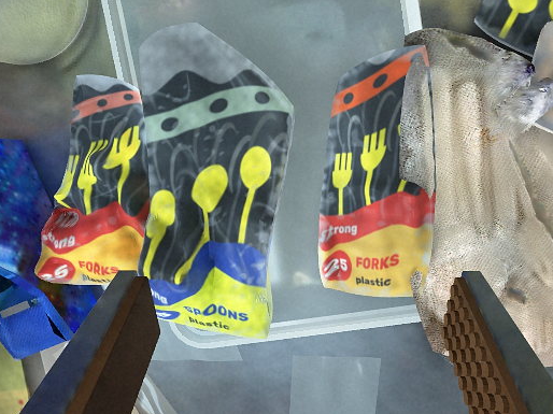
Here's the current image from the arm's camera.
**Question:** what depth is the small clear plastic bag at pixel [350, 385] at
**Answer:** approx. 31.8 centimeters

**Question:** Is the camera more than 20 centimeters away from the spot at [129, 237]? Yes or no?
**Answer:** yes

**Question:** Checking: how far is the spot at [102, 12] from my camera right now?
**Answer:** approx. 32.5 centimeters

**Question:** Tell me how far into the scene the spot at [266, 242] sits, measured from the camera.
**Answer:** approx. 27.7 centimeters

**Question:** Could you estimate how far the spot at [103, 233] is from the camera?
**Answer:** approx. 29.7 centimeters

